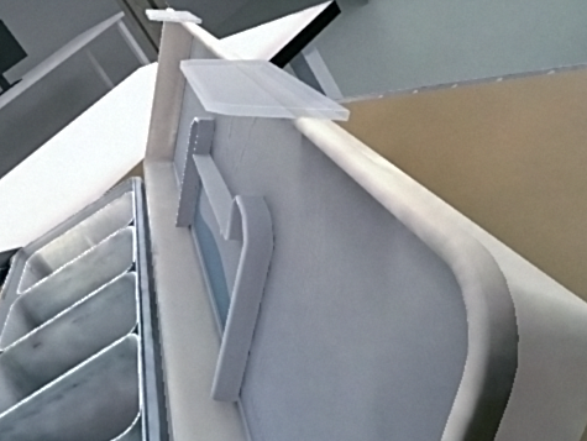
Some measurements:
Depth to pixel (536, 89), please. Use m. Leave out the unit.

0.436

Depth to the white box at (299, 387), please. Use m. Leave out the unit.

0.140

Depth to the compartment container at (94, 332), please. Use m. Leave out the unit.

0.302

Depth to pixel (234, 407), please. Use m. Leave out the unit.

0.186

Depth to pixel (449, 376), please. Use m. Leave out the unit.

0.088

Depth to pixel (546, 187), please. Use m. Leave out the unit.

0.352

